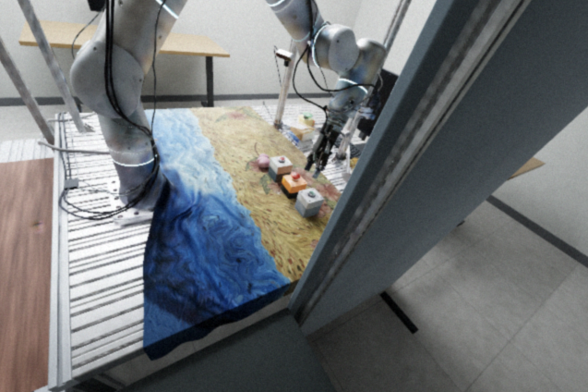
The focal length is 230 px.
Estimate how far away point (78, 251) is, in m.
0.651
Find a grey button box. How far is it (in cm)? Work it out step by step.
Location: (308, 207)
Endpoints: (294, 206), (323, 197)
Span in the image = √((323 - 294)² + (206 - 197)²) = 30 px
True span ≈ 11.6 cm
Distance from the camera = focal length × true span / span in the image = 230 × 11.6 / 30 = 88.9 cm
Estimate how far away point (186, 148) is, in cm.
107.4
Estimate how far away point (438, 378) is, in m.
1.306
